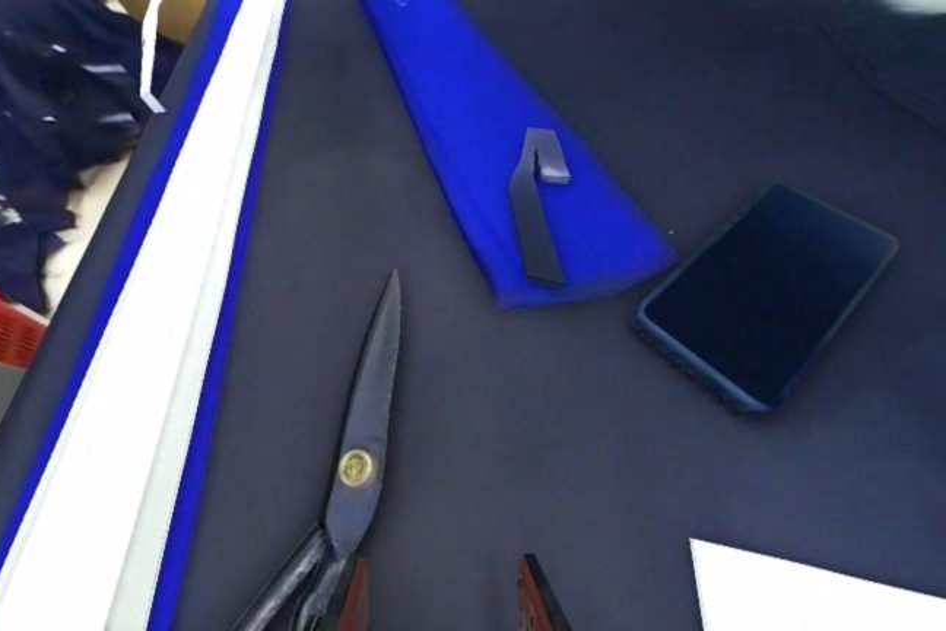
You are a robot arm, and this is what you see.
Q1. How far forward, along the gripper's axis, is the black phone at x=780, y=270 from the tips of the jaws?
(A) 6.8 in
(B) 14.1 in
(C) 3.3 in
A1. (C)

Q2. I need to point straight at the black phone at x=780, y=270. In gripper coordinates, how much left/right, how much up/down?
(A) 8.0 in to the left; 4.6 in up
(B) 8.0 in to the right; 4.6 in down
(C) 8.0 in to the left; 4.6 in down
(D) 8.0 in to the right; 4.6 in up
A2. (D)

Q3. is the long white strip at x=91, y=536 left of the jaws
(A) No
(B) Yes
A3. (B)

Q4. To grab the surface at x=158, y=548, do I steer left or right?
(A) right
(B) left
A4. (B)

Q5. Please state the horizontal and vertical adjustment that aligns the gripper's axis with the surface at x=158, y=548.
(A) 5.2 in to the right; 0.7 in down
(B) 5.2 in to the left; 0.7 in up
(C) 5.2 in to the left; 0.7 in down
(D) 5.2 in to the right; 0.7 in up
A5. (C)

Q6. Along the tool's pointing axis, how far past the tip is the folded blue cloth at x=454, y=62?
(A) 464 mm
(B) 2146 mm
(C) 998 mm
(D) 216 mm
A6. (D)

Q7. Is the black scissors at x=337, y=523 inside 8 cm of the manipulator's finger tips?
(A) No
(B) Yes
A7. (B)

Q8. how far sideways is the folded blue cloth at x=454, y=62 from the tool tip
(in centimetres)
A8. 1.8 cm to the right.

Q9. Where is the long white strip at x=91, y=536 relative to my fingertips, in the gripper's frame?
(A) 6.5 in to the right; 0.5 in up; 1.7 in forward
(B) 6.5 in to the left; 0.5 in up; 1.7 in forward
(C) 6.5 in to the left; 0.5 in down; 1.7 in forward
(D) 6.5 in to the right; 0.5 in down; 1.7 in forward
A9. (C)

